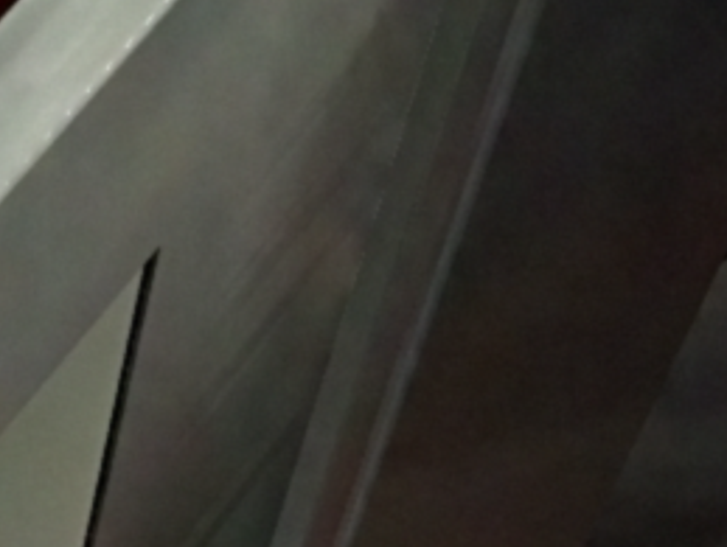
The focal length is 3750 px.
<question>How far away does pixel (85,49) sit from the point where this was shot in inches? Return JSON.</question>
<answer>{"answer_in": 24.0}</answer>
<question>Find the depth of pixel (310,169). (in inches) Return JSON.</question>
<answer>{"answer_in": 31.6}</answer>
<question>Give me the depth of pixel (183,276). (in inches) Return JSON.</question>
<answer>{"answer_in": 29.6}</answer>
<question>Depth reading at pixel (621,253) in inches? Return JSON.</question>
<answer>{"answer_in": 42.8}</answer>
<question>Can you tell if pixel (461,509) is closer to the camera than pixel (343,245)? Return JSON.</question>
<answer>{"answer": false}</answer>
<question>Pixel (405,110) is how far from the camera in inches? Return JSON.</question>
<answer>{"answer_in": 33.9}</answer>
